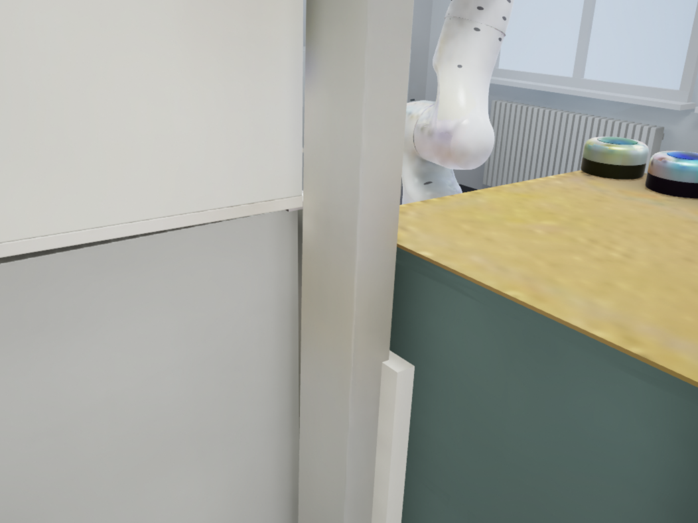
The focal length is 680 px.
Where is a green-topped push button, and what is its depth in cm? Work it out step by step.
Location: (604, 159)
Opposite edges: (613, 178), (615, 144)
Size in pixels = √((615 − 613)² + (178 − 144)²) = 34 px
Actual size ≈ 3.9 cm
Distance = focal length × actual size ÷ size in pixels = 680 × 3.9 ÷ 34 = 78.0 cm
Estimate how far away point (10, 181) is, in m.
0.436
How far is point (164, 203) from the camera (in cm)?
50.1
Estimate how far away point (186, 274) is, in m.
0.552
